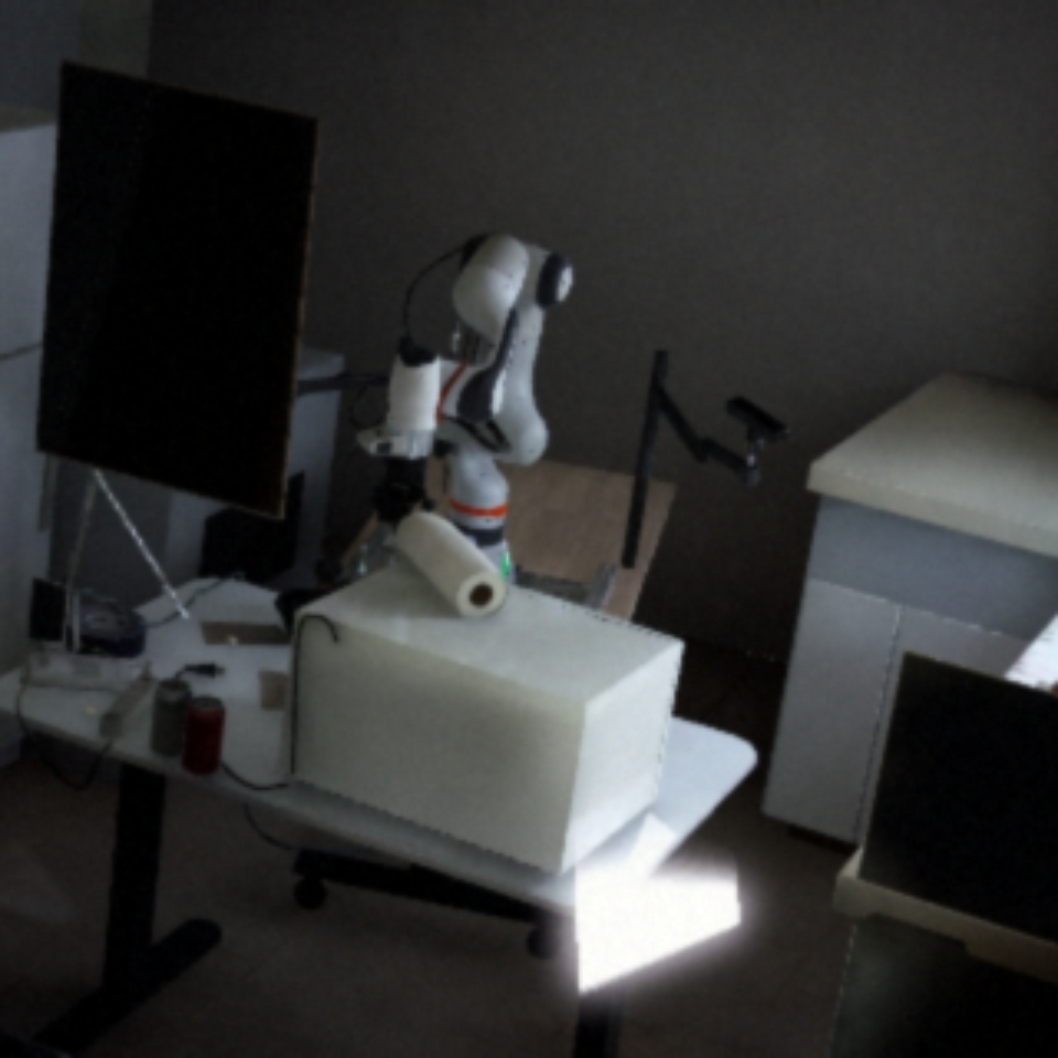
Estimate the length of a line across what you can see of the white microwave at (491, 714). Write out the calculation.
Physical size ≈ 65.4 cm
Endpoints: (291, 648), (660, 771)
Apparent size = √((660 - 291)² + (771 - 648)²) = 389 px
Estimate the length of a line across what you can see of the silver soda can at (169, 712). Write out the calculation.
Physical size ≈ 13.3 cm
Endpoints: (166, 756), (173, 677)
Apparent size = √((173 - 166)² + (756 - 677)²) = 79 px
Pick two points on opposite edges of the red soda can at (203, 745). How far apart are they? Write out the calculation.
Physical size ≈ 13.7 cm
Endpoints: (203, 694), (203, 776)
Apparent size = 776 - 694 = 82 px
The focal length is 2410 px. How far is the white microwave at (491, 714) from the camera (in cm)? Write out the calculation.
Depth = focal length · physical size / apparent size = 2410 · 65.4 / 389 = 405.2 cm
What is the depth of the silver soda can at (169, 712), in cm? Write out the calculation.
Depth = focal length · physical size / apparent size = 2410 · 13.3 / 79 = 405.7 cm
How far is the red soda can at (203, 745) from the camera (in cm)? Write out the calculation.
Depth = focal length · physical size / apparent size = 2410 · 13.7 / 82 = 402.6 cm
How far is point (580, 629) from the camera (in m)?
3.991
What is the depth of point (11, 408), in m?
5.119
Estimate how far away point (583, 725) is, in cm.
370.7
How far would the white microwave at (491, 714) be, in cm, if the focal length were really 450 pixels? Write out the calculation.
Depth = focal length · physical size / apparent size = 450 · 65.4 / 389 = 75.7 cm
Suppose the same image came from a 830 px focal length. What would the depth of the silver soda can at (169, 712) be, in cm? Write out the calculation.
Depth = focal length · physical size / apparent size = 830 · 13.3 / 79 = 139.7 cm
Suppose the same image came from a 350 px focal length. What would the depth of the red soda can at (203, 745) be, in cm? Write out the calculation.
Depth = focal length · physical size / apparent size = 350 · 13.7 / 82 = 58.5 cm
